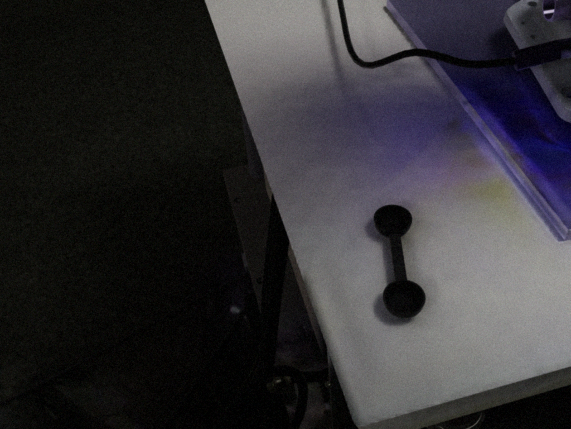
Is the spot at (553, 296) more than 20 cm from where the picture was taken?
Yes
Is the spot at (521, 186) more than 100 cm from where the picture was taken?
No
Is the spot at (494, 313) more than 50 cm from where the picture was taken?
No
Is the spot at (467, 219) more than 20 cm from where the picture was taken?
Yes
